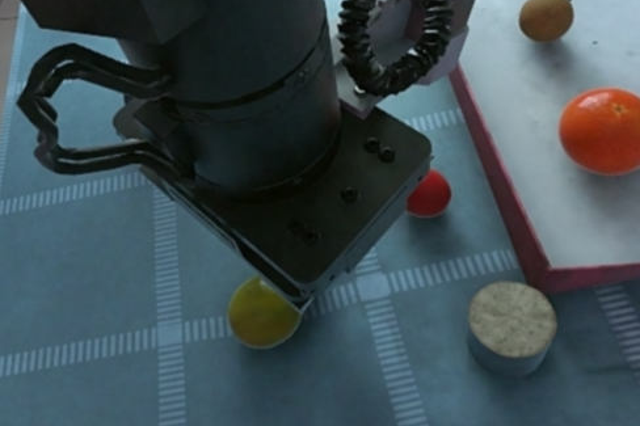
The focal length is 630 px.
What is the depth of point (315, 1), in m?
0.16
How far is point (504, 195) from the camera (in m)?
0.30
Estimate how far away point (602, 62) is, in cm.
35.2
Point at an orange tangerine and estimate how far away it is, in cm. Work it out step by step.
Pixel: (585, 125)
Endpoints: (609, 88), (609, 175)
Size in the image = 175 - 88 = 87 px
True size: about 4.2 cm
Distance from the camera = focal length * true size / size in the image = 630 * 4.2 / 87 = 30.4 cm
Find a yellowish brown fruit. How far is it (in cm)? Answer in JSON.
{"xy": [552, 19], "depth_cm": 34.4}
